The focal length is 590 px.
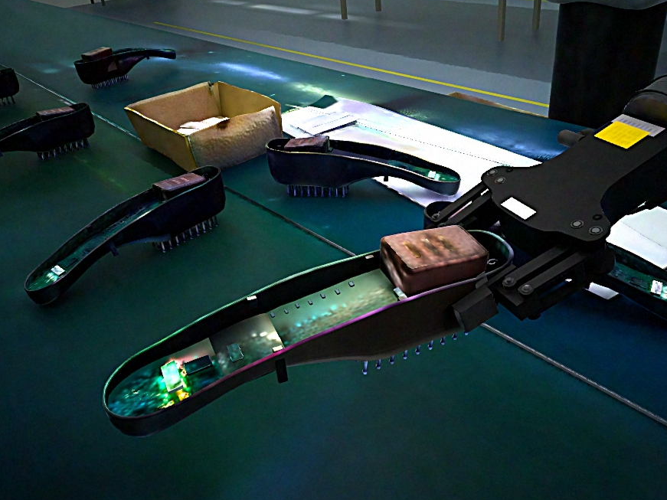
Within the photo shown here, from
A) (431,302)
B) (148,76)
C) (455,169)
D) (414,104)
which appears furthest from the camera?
(148,76)

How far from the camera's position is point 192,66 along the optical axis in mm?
1214

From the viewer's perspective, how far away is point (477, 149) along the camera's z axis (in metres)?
0.706

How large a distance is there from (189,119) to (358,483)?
66.9 cm

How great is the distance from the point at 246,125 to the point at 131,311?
1.054ft

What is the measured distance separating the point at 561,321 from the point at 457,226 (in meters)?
0.171

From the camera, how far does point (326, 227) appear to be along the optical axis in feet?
1.915

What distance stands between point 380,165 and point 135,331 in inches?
11.00

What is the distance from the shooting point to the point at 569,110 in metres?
0.790

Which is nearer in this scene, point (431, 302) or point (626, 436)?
point (431, 302)

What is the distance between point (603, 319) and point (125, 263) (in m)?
0.420

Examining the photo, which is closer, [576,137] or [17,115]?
[576,137]

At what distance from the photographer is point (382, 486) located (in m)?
0.328

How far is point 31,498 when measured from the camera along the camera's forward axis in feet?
1.135

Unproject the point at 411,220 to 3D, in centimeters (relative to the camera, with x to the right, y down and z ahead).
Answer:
(7.7, -2.8, 57.8)

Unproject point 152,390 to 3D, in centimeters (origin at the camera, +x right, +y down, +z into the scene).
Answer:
(-7.9, 6.1, 26.1)

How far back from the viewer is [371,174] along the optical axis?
603mm

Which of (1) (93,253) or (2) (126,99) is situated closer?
(1) (93,253)

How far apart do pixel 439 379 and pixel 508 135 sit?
1.474 feet

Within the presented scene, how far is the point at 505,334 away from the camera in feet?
1.391

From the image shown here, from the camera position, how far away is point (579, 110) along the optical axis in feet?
2.556

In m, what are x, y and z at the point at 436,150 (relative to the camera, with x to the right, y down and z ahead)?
(0.125, -0.121, 0.718)

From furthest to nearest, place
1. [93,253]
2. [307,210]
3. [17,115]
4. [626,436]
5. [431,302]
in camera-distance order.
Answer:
[17,115]
[307,210]
[93,253]
[626,436]
[431,302]
